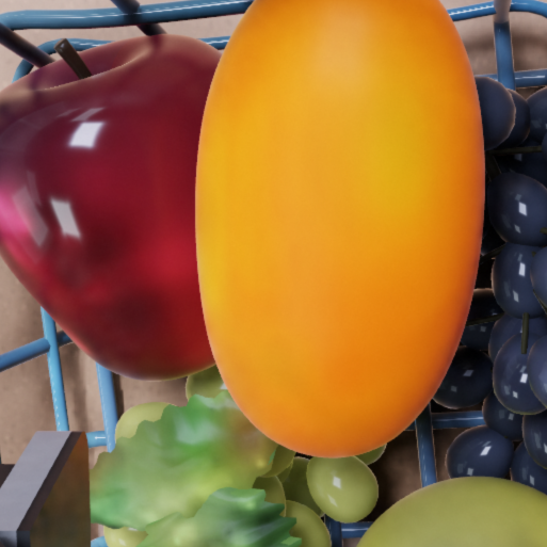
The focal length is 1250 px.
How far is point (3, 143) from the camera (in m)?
0.27
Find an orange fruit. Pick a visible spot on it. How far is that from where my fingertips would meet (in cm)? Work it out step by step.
Where the fingertips would meet: at (341, 488), depth ≈ 18.7 cm
Orange fruit: at (339, 112), depth ≈ 22.9 cm
Forward = object depth - fingertip depth = 22.9 - 18.7 = 4.2 cm
Right of the fingertips ≈ 0.1 cm
Down from the fingertips ≈ -5.9 cm
Straight-line distance = √(forward² + right² + down²) = √(4.2² + 0.1² + (-5.9)²) = 7.2 cm
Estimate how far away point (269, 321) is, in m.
0.25
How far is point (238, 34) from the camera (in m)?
0.24
